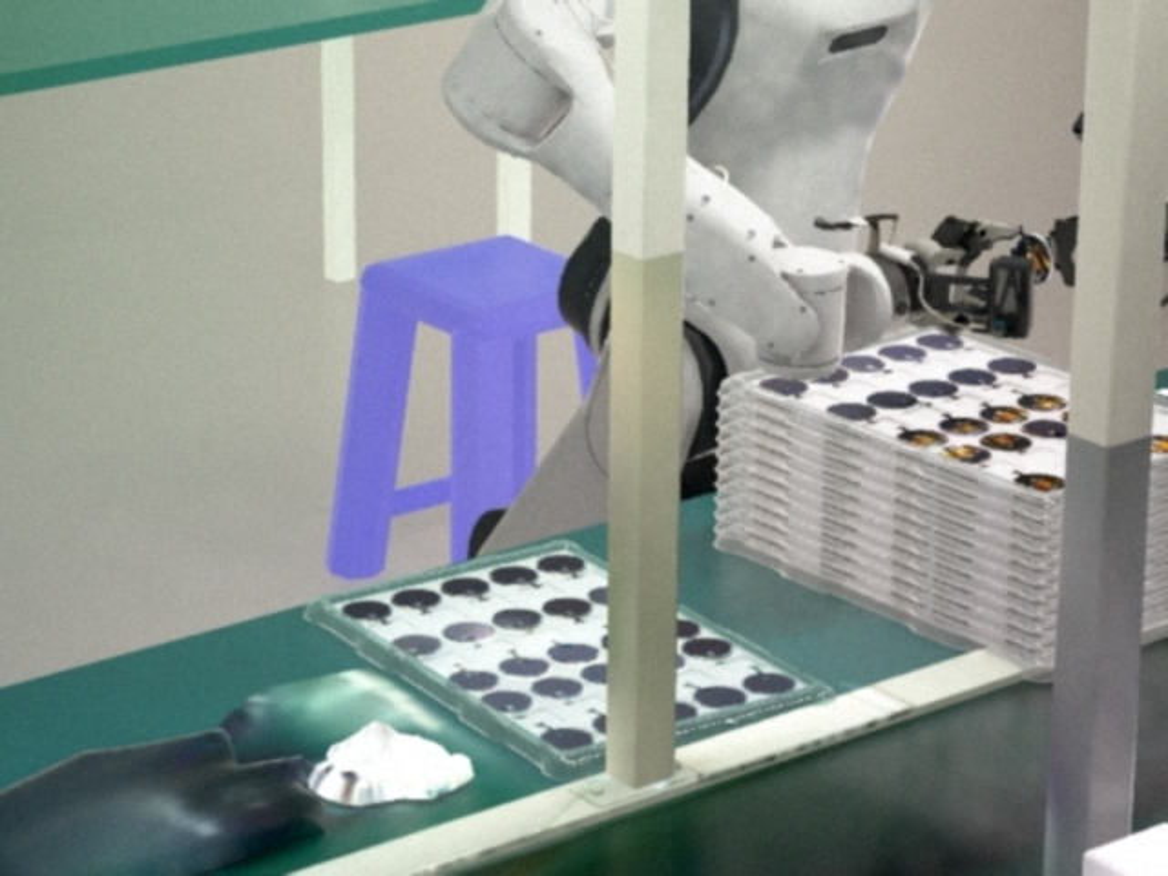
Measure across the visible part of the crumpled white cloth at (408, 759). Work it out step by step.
True size ≈ 11.6 cm
Endpoints: (314, 769), (459, 754)
Apparent size = sqrt((459 - 314)^2 + (769 - 754)^2) = 146 px
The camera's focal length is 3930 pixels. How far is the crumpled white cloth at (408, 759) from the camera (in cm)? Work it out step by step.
Distance from the camera = focal length * true size / apparent size = 3930 * 11.6 / 146 = 312.2 cm
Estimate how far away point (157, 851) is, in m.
2.974
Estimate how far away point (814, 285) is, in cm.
330.4
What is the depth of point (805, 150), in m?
3.729
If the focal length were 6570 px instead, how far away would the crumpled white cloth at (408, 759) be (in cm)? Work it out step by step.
Distance from the camera = focal length * true size / apparent size = 6570 * 11.6 / 146 = 522.0 cm
